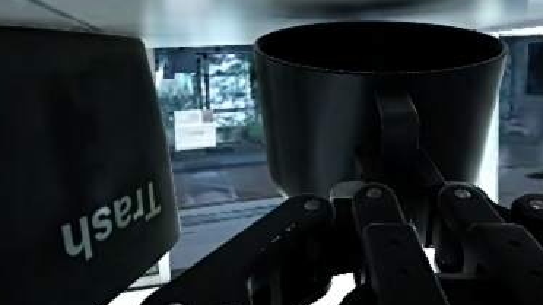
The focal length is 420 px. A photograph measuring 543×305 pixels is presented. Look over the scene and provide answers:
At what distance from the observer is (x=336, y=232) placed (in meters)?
0.116

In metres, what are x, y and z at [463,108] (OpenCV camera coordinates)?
(0.080, -0.018, 0.170)

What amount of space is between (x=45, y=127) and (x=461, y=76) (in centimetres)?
21.7

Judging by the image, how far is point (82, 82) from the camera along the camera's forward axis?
0.872ft

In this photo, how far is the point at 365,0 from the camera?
0.623ft

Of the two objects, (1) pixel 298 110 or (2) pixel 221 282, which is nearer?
(2) pixel 221 282

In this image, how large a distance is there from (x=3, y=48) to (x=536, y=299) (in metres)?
0.252

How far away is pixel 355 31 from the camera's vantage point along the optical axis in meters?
0.270

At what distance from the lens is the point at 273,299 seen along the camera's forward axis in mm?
105

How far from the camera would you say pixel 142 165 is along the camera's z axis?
1.042 ft

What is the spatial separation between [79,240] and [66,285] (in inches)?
0.97

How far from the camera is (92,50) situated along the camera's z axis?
276 mm

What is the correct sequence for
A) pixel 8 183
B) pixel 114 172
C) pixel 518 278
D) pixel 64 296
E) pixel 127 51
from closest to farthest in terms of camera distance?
pixel 518 278, pixel 8 183, pixel 64 296, pixel 114 172, pixel 127 51

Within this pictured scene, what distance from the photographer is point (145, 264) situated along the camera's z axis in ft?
1.047

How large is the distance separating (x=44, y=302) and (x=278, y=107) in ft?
0.548

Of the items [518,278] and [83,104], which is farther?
[83,104]

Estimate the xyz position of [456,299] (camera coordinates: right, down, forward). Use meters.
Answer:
(0.037, 0.029, 0.086)
